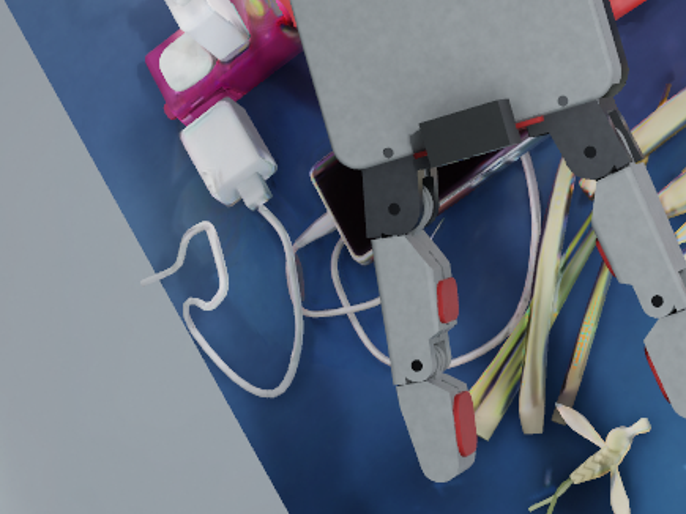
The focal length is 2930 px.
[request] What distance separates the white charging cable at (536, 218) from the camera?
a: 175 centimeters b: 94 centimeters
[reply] a: 175 centimeters
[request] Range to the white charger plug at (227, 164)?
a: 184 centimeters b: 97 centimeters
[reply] a: 184 centimeters
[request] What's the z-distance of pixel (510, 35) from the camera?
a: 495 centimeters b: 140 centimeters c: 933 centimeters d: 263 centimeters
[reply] b: 140 centimeters
